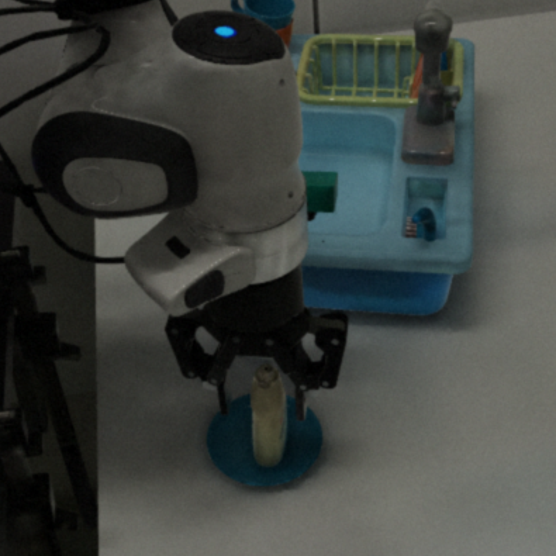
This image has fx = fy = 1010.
Quick one: depth of the cream soap bottle at column 269, row 379? No need to be exact.

0.82 meters

Quick one: depth of the yellow-green dish rack at column 308, row 44? No need to be exact.

1.17 meters

Quick one: depth of the point at column 515, row 330? No need to be exact.

0.97 meters

Quick one: depth of the grey toy faucet at column 421, row 142? No need to be exact.

1.01 meters

